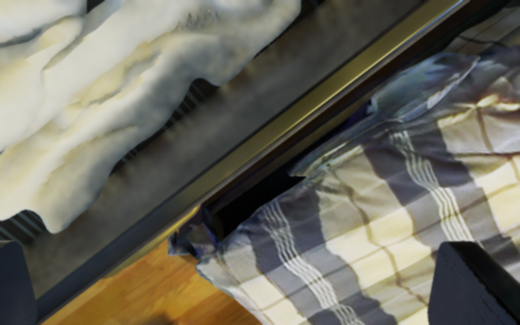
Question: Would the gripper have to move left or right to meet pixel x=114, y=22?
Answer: Left, I think.

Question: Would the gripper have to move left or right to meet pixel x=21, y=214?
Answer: Left, I think.

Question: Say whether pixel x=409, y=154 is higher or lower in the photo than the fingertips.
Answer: Pixel x=409, y=154 is higher in the photo.

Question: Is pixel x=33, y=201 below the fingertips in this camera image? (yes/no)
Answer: No.

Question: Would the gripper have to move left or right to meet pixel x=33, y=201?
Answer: Left, I think.

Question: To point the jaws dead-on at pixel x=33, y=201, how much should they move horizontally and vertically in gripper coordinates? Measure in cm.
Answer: It's 9.8 cm left and 2.3 cm down.

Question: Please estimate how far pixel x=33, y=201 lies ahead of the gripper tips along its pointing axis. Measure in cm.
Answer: About 7.7 cm along the axis.

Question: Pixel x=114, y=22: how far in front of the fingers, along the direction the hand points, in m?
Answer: Looks like 0.079 m.

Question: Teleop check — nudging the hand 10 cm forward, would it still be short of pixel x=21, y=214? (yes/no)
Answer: yes

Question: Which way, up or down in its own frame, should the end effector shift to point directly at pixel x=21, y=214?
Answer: You'd move down.

